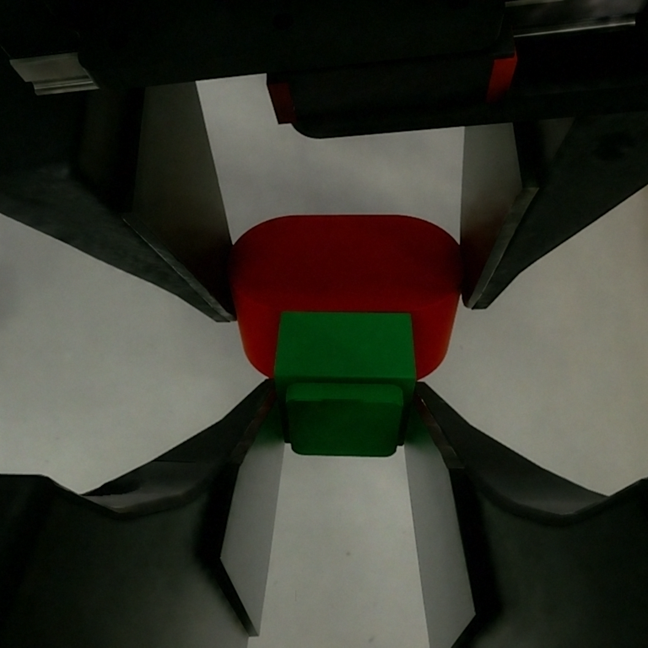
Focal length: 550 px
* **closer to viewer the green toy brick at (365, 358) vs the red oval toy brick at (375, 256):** the green toy brick
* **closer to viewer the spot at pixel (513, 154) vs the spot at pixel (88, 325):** the spot at pixel (513, 154)
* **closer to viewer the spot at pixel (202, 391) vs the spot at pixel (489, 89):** the spot at pixel (489, 89)
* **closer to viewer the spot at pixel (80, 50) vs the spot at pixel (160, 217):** the spot at pixel (80, 50)
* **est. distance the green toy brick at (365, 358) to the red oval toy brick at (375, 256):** 3.4 centimetres
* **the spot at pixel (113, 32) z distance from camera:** 6.6 centimetres
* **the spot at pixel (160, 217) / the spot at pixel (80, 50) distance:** 4.3 centimetres
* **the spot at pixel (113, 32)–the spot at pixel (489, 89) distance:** 4.7 centimetres
